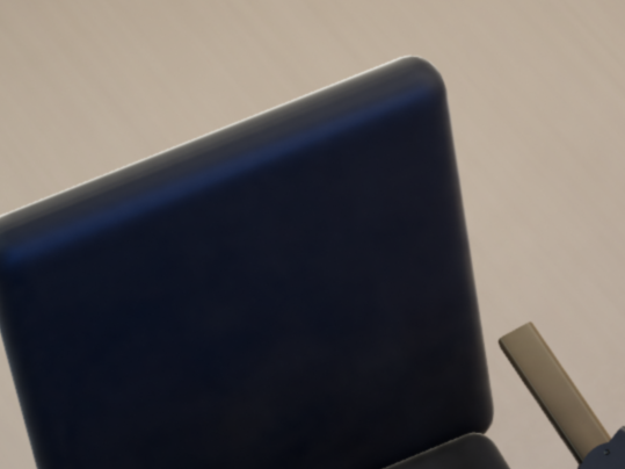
<question>How far does pixel (309, 116) lie from the point of view of this shot, in m? Tell me briefly.</question>
<answer>4.24 meters from the camera.</answer>
<question>How far from the camera would you say pixel (162, 137) is, in m? Tell me briefly.</question>
<answer>About 5.71 meters from the camera.</answer>
<question>the depth at pixel (82, 194), in m? Tell me briefly.</question>
<answer>4.21 meters, roughly.</answer>
<question>Depth reading at pixel (293, 110), in m? Tell me briefly.</question>
<answer>About 4.25 meters from the camera.</answer>
